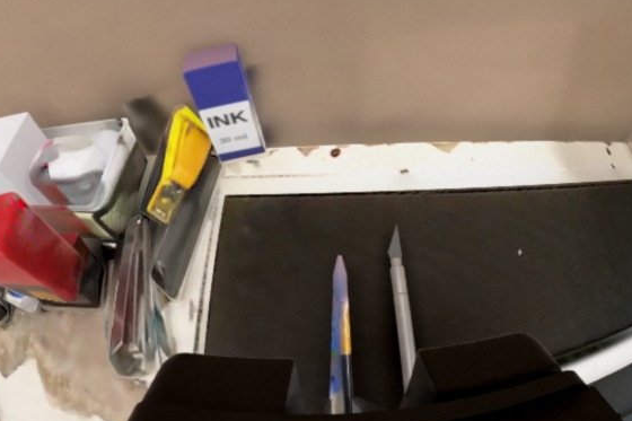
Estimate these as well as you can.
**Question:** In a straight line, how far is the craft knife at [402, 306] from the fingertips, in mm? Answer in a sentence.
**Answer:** The Euclidean distance from the gripper fingertips to the craft knife at [402, 306] is 69 mm.

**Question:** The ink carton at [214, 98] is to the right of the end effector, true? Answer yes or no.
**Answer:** no

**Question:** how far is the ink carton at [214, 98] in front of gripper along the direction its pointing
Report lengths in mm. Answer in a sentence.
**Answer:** The axial distance from the jaws to the ink carton at [214, 98] is 125 mm.

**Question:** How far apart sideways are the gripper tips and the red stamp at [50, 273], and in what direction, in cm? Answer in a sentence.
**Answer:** For the fingers to line up with the red stamp at [50, 273], the hand should shift 16.8 cm to the left.

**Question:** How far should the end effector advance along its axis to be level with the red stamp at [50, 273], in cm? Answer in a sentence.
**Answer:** The along-axis distance from the fingertips to the red stamp at [50, 273] works out to 3.0 cm.

